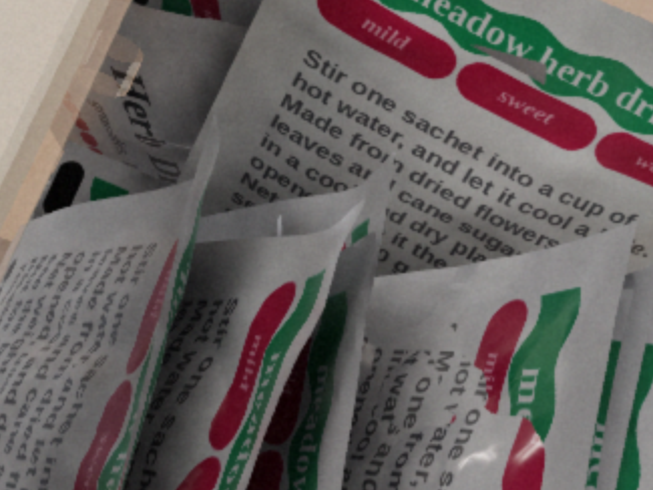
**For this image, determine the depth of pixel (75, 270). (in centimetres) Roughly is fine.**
15

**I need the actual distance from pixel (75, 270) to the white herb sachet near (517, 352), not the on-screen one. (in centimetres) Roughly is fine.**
6

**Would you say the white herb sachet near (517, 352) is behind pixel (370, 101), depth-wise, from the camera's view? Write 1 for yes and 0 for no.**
0

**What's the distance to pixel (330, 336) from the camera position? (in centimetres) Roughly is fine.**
12

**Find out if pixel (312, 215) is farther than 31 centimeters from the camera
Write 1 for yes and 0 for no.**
0

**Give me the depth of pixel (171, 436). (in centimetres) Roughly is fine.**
12

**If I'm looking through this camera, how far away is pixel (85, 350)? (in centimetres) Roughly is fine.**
14

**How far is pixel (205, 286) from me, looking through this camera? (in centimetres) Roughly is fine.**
14

